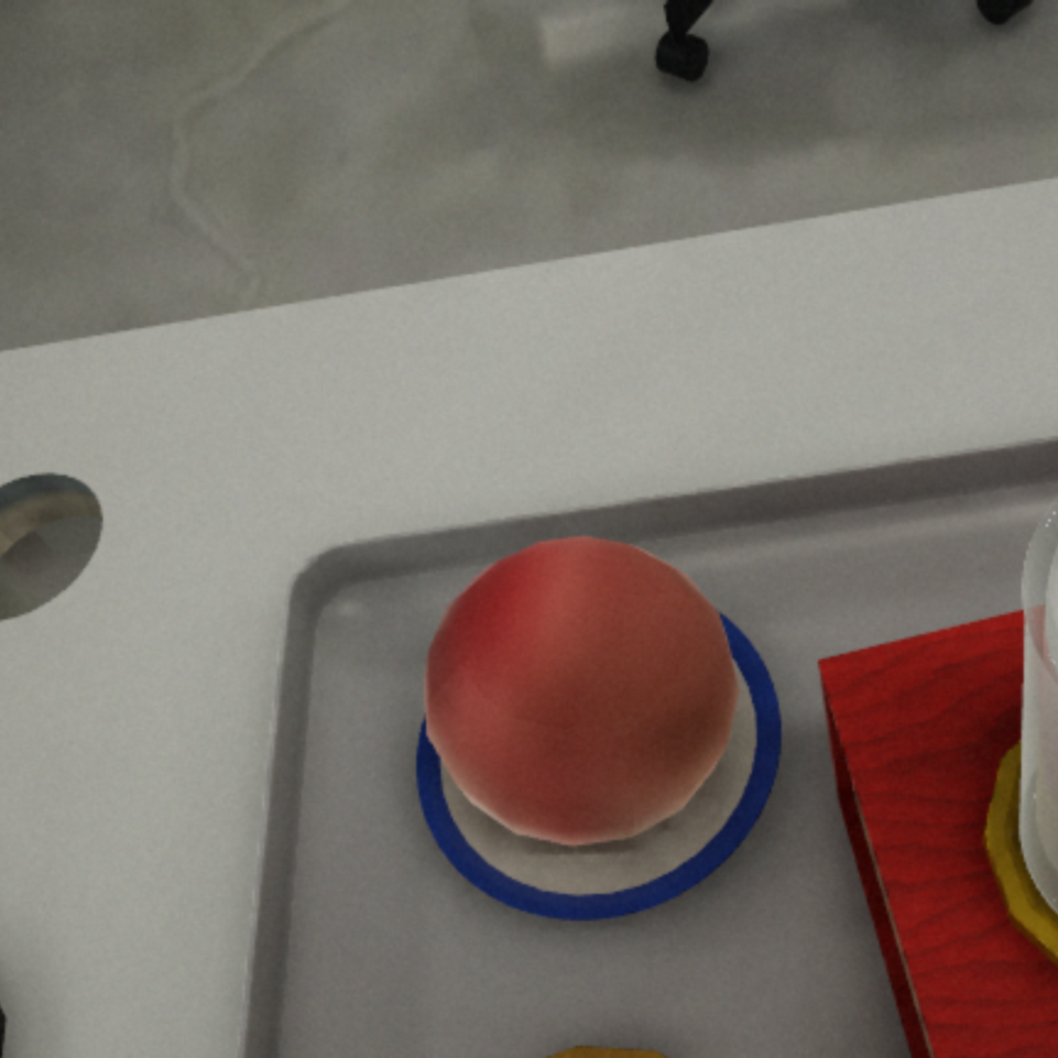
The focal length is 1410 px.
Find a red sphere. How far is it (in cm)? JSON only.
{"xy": [557, 728], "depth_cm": 31.7}
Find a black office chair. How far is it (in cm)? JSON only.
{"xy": [672, 55], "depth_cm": 169.6}
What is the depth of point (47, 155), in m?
1.880
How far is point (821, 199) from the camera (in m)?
1.576
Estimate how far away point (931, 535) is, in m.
0.405
